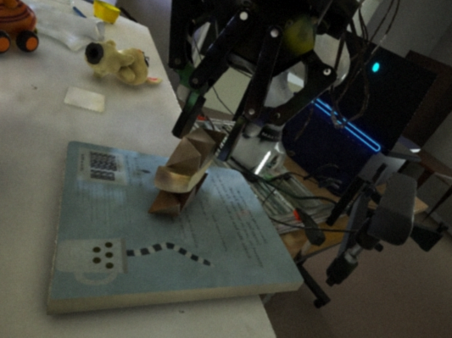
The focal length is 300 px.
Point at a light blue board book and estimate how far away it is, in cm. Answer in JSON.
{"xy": [122, 252], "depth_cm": 19.4}
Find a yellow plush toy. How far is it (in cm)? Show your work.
Position in the image: (103, 55)
Edges: (84, 55), (149, 67)
Size in the image = √((149 − 84)² + (67 − 55)²) = 66 px
True size ≈ 9.1 cm
Depth = focal length × true size / size in the image = 300 × 9.1 / 66 = 41.4 cm
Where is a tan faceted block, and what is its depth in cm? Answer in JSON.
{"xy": [183, 185], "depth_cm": 22.2}
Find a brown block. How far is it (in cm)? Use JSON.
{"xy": [163, 204], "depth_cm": 23.0}
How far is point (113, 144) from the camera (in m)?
0.318
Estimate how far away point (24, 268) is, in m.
0.175
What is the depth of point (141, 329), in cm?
17.6
